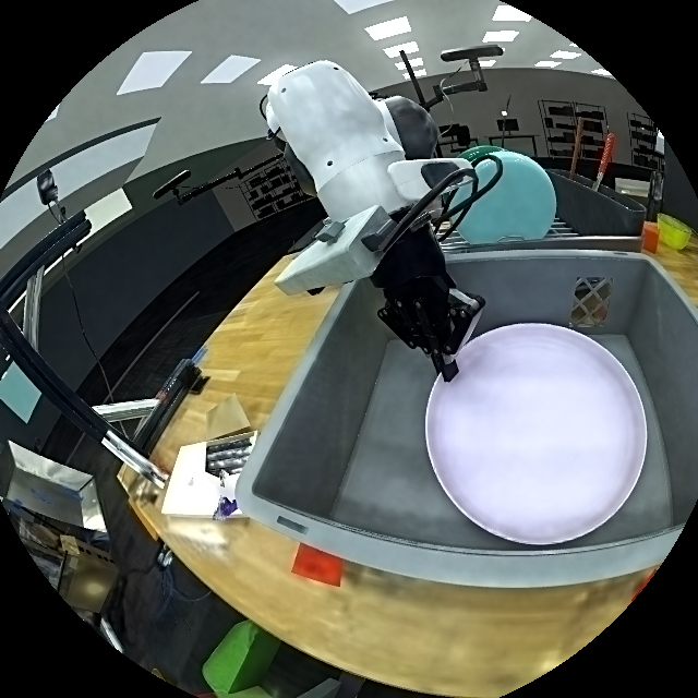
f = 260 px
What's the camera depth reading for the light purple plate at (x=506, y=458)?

19.7 cm

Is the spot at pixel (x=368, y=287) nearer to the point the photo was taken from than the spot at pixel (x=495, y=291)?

no

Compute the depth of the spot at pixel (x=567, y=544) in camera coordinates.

11.9 cm

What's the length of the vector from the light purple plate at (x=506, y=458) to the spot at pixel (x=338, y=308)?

22.4 cm

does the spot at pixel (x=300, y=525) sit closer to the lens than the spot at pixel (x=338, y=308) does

yes

